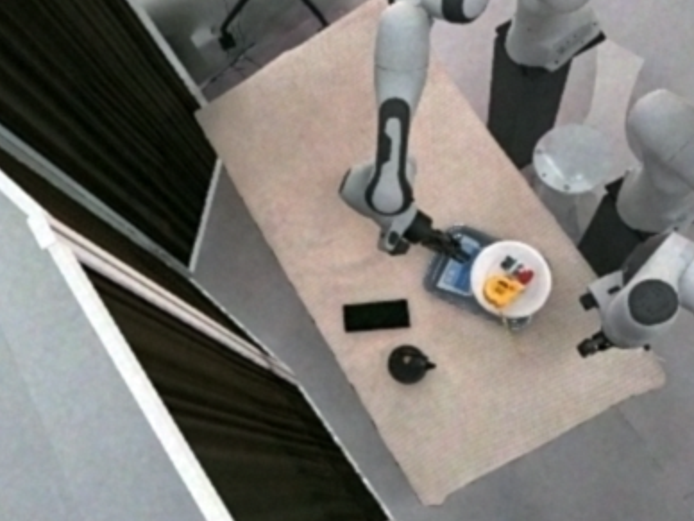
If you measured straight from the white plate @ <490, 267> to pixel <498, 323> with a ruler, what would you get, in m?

approximately 0.13 metres

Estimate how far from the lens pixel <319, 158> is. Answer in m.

approximately 2.07 metres

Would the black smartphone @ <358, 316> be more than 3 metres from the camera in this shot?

nope

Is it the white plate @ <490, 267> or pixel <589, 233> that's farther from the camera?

pixel <589, 233>

